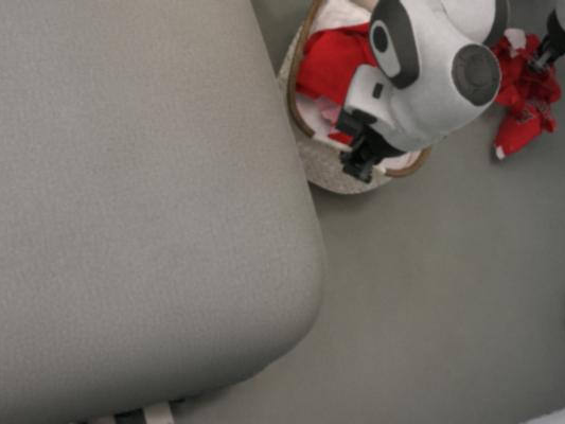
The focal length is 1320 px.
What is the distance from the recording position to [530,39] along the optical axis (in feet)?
6.932

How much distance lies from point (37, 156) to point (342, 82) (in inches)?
22.96

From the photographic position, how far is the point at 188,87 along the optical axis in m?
1.527

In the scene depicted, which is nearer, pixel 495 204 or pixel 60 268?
pixel 60 268

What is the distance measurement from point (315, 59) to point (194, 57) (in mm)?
354

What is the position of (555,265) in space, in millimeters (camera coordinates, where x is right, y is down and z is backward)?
(439, 86, -2117)

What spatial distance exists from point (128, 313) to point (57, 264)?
0.312 ft

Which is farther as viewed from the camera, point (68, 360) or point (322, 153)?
point (322, 153)

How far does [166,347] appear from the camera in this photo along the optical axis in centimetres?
146.5

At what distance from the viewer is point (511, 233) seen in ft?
6.885

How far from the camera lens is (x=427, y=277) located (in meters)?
2.013

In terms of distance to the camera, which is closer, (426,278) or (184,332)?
(184,332)

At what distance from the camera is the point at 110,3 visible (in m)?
1.518

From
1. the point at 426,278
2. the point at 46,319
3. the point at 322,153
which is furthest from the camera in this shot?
the point at 426,278

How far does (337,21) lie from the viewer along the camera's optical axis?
1953 mm

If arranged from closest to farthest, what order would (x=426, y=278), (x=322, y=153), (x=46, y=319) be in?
(x=46, y=319), (x=322, y=153), (x=426, y=278)

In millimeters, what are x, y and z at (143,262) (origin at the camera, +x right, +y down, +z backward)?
(-152, 55, -1445)

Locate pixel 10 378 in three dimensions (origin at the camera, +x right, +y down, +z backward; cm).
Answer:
(-28.4, 17.4, -137.8)

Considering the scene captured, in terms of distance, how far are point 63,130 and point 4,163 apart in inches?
3.04

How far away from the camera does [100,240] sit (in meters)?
1.427

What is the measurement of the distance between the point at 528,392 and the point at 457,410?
0.133 meters

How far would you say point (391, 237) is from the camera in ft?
6.583

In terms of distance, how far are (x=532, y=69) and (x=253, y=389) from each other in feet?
2.216
